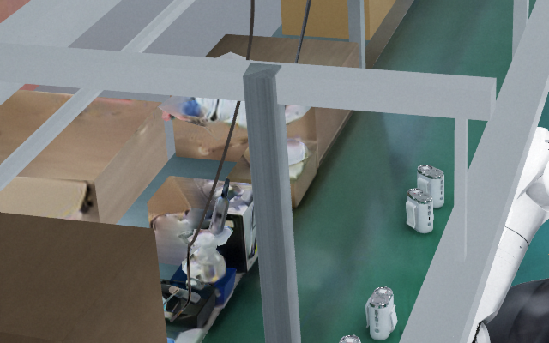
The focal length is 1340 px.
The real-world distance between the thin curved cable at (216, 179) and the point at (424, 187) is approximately 0.85 m.
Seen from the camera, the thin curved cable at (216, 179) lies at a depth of 2.26 m.
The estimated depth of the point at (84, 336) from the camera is 1.98 m.
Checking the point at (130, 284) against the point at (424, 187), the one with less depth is the point at (130, 284).
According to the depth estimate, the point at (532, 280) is 2.62 m from the camera.
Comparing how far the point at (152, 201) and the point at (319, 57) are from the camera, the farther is the point at (319, 57).
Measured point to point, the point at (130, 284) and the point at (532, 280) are 0.89 m apart.
